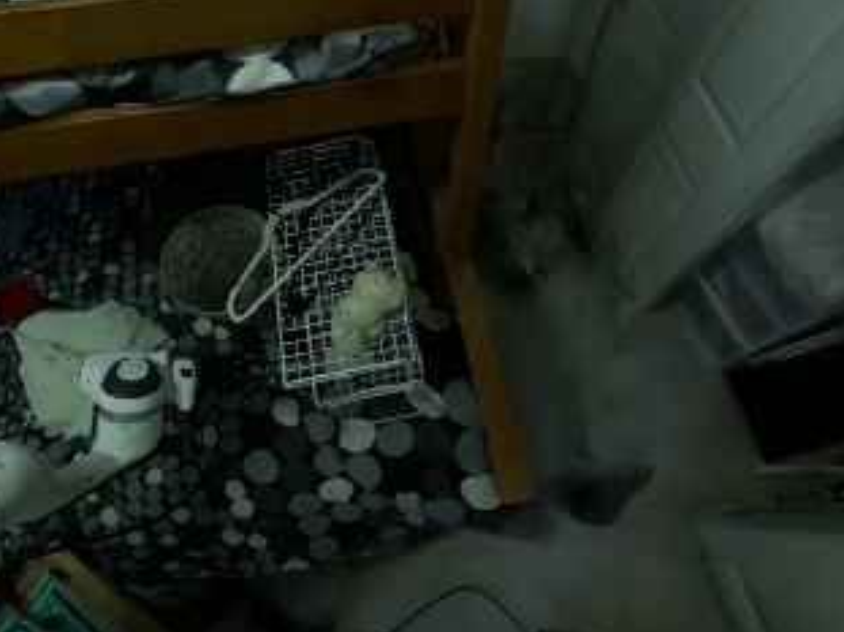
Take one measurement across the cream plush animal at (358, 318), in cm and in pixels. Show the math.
Actual size ≈ 15.8 cm
Edge pixels: (337, 347), (390, 276)
Apparent size = √((390 - 337)² + (347 - 276)²) = 89 px
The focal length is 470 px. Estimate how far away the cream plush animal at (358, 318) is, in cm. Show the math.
Distance = focal length × actual size / apparent size = 470 × 15.8 / 89 = 83.4 cm
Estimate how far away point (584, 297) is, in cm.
216.8
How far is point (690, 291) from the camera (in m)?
2.12
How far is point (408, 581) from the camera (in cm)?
171.3
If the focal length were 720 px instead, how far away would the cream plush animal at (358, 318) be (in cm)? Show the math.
Distance = focal length × actual size / apparent size = 720 × 15.8 / 89 = 127.8 cm
